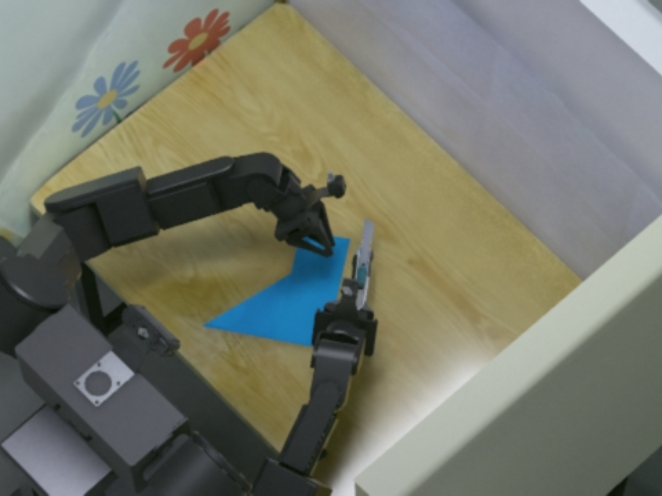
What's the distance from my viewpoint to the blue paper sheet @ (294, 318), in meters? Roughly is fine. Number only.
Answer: 4.5
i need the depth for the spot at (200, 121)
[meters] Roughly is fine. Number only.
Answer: 4.7
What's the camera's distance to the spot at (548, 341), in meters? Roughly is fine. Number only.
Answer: 3.6
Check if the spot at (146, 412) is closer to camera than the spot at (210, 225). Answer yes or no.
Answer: Yes
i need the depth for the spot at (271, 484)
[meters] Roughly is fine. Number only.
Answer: 4.2
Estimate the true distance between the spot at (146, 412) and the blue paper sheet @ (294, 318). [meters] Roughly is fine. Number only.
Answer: 0.6
